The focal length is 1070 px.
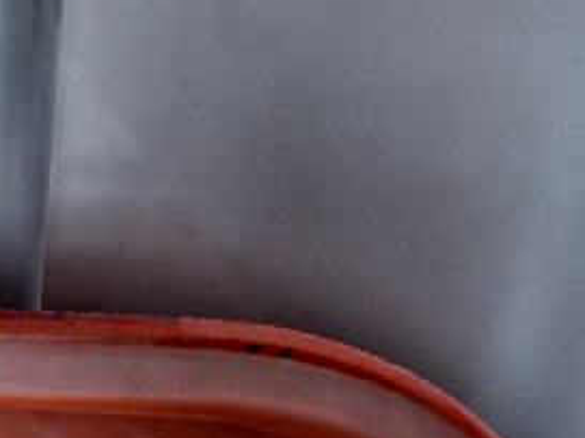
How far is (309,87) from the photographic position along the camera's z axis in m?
0.134

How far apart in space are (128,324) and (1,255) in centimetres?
2.3

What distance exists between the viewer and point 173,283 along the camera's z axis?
0.463 ft

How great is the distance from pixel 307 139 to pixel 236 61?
0.046 feet

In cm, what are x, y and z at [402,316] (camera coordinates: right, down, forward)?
(1.5, 1.3, 14.9)

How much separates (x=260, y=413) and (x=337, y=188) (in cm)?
3.0

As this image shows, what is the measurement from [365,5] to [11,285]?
0.056 metres

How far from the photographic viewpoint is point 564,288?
0.152 metres

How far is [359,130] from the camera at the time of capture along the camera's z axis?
138mm

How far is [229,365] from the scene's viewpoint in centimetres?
12.3

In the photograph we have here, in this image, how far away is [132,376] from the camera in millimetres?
121

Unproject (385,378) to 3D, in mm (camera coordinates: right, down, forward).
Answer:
(11, 19, 127)

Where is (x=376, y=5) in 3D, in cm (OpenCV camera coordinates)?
(1.0, -2.6, 13.2)

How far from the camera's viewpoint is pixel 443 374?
0.506ft

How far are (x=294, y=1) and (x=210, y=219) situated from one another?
0.030 meters

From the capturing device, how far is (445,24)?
13.4 cm

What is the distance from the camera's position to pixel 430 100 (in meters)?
0.138
